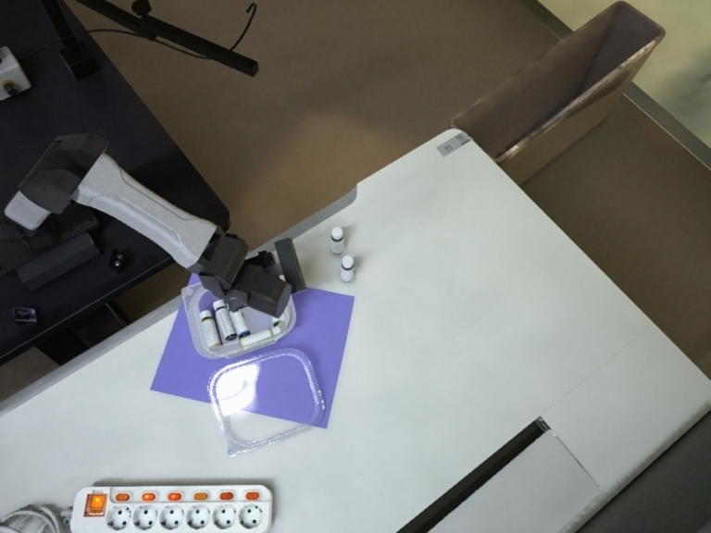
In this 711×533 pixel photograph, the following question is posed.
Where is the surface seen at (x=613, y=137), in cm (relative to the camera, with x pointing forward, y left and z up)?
(228.4, -97.7, 48.9)

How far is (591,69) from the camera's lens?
224.9 centimetres

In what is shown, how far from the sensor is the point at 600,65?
2.206 m

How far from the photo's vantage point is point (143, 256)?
1194 millimetres

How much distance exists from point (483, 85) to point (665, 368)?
5.045 ft

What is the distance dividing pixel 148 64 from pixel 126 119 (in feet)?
3.834

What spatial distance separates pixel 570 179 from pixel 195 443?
168.1 cm

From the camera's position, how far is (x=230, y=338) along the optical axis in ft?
3.701

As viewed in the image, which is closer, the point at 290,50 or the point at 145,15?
the point at 145,15

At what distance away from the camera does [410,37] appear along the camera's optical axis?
97.69 inches

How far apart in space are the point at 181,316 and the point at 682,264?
1.708 meters

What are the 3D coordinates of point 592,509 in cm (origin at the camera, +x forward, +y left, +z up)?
(102.7, -40.3, -41.4)

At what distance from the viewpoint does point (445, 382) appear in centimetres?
111.7

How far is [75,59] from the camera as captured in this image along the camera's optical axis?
136.9 cm

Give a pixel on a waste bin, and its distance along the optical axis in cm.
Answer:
(576, 92), 233.4 cm

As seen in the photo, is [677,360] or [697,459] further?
[677,360]

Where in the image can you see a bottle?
[220, 305]

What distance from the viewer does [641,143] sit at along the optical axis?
7.462ft

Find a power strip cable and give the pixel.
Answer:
(56, 524)

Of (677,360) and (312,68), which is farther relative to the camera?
(312,68)
